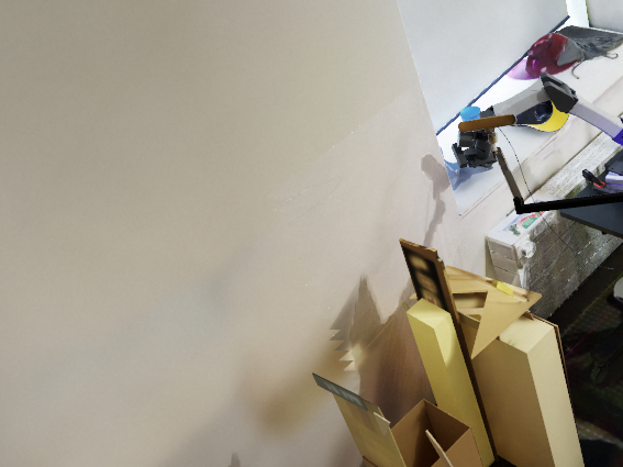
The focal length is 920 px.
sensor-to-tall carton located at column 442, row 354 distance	2.95 metres
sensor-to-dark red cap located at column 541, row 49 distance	3.77 metres
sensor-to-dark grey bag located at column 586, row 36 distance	3.93 metres
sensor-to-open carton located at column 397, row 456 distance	2.61 metres
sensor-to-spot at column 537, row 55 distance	3.77 metres
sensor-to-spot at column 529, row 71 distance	3.80 metres
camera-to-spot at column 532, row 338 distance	2.78 metres
